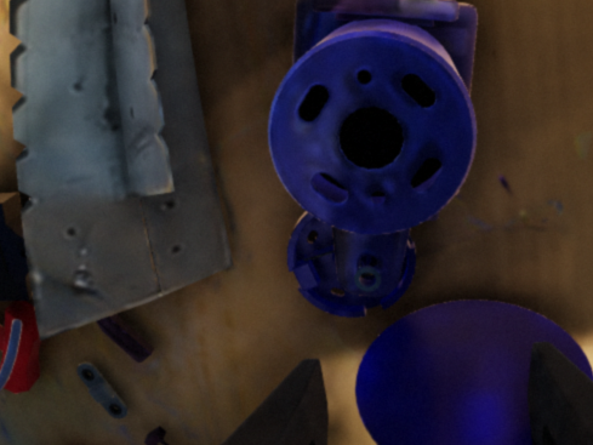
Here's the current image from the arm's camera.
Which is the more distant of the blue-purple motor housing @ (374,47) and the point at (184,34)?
point at (184,34)
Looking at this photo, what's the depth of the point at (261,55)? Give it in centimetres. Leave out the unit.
12.9
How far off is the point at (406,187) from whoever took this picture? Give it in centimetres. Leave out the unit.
8.8
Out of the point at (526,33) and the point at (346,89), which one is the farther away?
point at (526,33)
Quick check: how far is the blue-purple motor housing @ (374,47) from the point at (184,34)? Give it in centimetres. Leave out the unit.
6.0
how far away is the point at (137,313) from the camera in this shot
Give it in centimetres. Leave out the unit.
15.7
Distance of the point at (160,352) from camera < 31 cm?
Yes.
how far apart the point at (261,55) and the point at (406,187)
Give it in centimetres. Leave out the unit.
5.5
